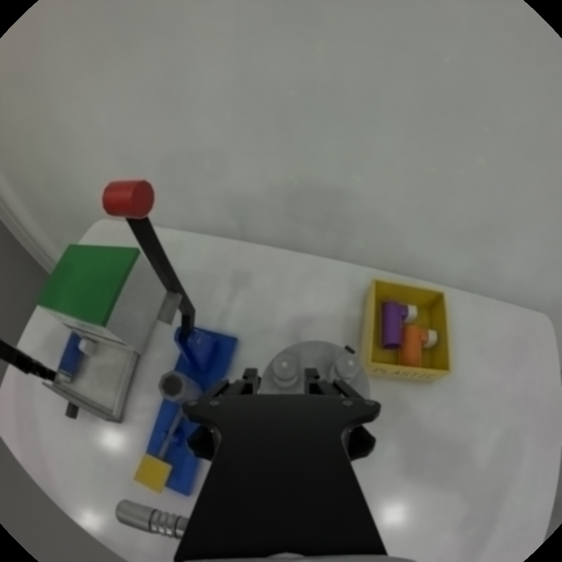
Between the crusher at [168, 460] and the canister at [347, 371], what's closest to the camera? The canister
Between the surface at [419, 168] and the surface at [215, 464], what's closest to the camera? The surface at [215, 464]
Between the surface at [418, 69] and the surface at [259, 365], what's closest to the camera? The surface at [418, 69]
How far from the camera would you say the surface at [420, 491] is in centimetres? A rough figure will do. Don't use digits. Twenty-three centimetres
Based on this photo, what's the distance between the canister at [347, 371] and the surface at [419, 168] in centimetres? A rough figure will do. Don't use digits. Twenty-five centimetres
